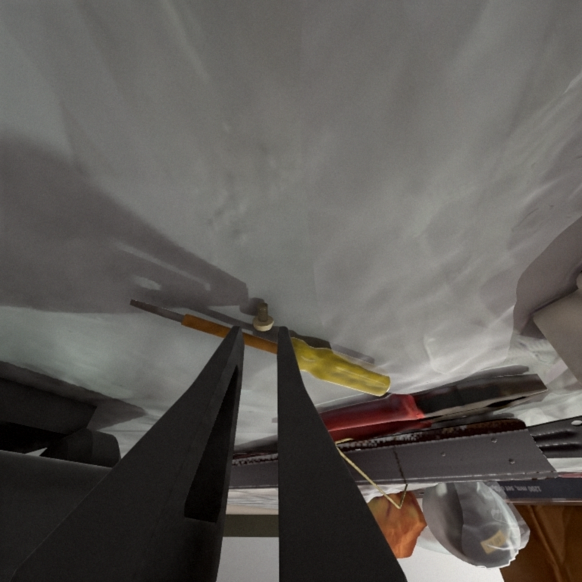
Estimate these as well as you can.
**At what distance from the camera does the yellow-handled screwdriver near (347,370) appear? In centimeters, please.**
14.0 centimeters

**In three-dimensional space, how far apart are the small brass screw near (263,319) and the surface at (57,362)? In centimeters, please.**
15.4 centimeters

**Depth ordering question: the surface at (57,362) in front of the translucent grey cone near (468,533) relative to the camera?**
Yes

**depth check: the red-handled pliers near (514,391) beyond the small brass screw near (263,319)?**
Yes

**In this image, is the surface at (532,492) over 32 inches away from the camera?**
No

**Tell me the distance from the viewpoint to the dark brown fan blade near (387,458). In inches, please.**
10.0 inches

